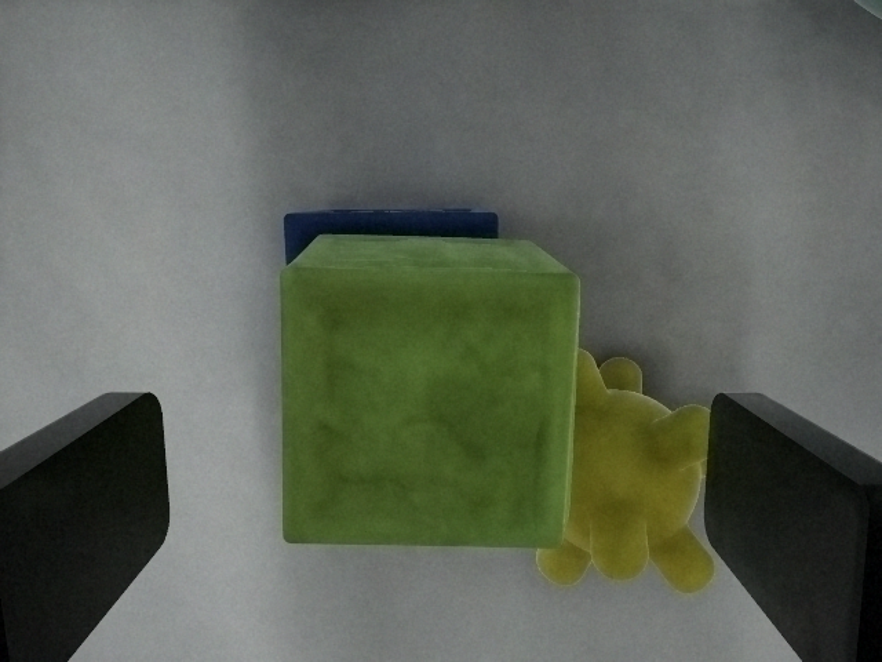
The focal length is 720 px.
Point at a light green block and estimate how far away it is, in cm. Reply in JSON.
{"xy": [372, 435], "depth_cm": 13.2}
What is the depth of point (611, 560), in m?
0.178
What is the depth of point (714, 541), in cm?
9.9
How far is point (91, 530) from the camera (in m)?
0.081
